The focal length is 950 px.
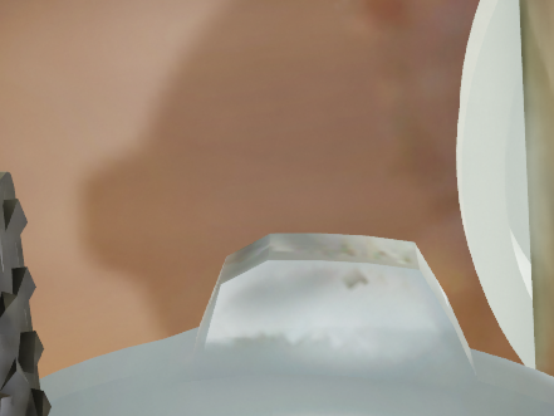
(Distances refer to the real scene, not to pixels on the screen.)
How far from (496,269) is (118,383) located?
0.065m

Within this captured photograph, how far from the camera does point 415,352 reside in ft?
0.253

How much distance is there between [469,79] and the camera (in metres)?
0.121

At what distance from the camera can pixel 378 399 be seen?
7.5cm

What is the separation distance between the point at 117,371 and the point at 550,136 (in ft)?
0.180

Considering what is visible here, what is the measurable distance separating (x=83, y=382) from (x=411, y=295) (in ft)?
0.096

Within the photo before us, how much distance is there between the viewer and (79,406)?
8.0 centimetres

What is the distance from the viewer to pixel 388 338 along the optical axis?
0.251ft

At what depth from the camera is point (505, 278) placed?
0.129m

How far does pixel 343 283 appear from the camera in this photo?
7.5cm

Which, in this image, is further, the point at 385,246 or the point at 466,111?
the point at 466,111

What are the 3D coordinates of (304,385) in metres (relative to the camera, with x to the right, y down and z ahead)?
(0.002, 0.014, 0.077)

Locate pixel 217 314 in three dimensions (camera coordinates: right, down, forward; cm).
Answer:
(-0.5, 0.9, 7.7)

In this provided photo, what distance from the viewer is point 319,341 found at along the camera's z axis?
7.7 cm

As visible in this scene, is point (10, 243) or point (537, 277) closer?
point (10, 243)

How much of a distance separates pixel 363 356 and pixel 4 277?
1.15 inches

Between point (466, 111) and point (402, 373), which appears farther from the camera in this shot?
point (466, 111)

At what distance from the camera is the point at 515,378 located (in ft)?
0.265

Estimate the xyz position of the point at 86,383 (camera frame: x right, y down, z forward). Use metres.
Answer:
(-0.016, 0.015, 0.081)
